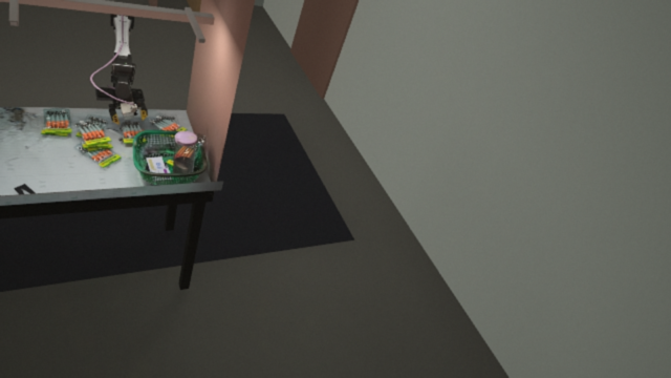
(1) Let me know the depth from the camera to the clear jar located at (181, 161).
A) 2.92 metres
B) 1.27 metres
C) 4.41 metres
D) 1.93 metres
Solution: D
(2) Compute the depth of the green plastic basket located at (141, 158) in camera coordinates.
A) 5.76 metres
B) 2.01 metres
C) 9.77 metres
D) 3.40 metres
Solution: B
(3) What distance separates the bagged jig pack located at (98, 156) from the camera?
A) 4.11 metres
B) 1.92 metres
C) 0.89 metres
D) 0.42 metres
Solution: B
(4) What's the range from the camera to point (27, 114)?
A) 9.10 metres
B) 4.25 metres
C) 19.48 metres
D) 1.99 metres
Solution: D
